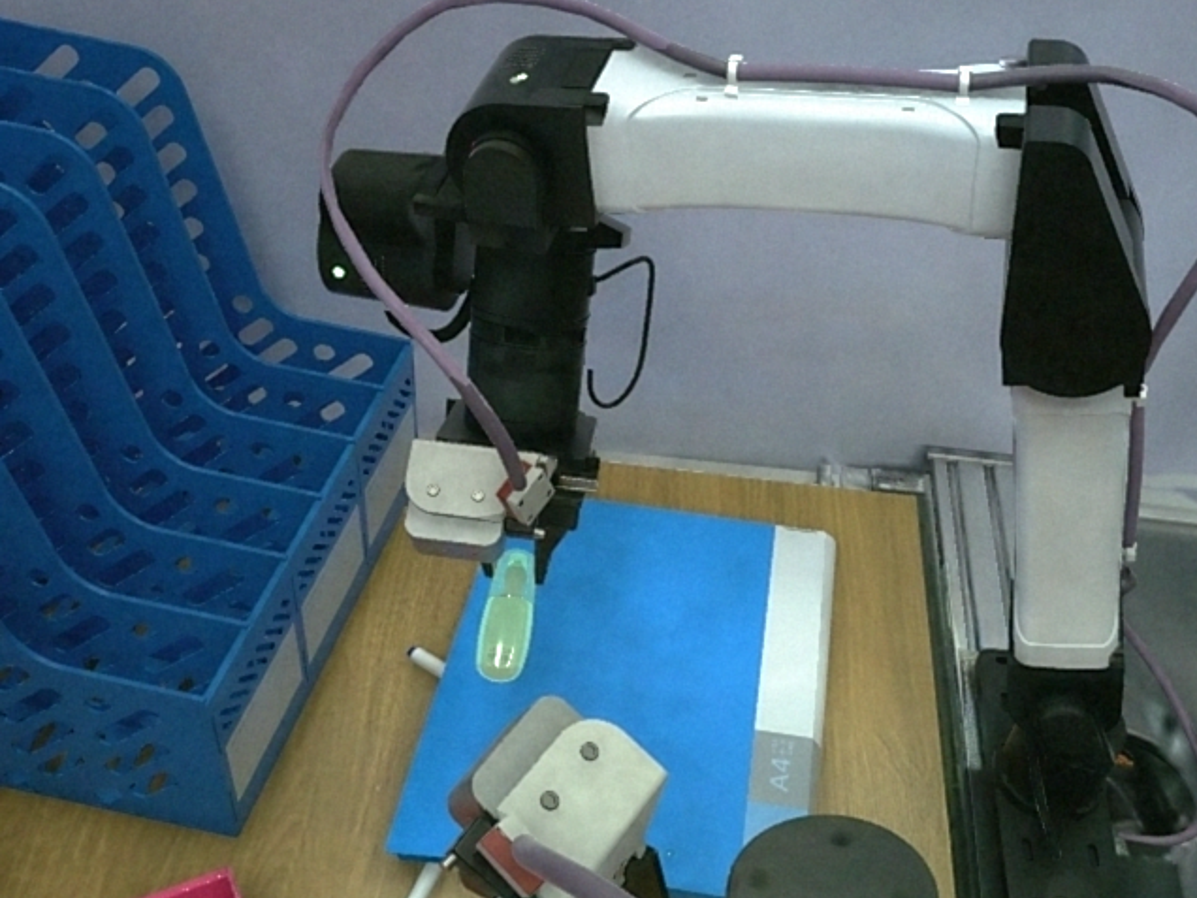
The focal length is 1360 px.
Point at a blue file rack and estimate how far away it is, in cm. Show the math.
Pixel: (70, 494)
Edge pixels: (208, 150), (208, 831)
Apparent span = 831 − 150 = 681 px
True span ≈ 41.2 cm
Depth = focal length × true span / apparent span = 1360 × 41.2 / 681 = 82.3 cm
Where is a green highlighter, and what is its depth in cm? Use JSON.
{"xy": [492, 652], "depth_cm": 71.5}
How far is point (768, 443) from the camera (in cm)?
109.0
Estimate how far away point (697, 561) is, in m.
0.96
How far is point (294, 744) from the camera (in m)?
0.83
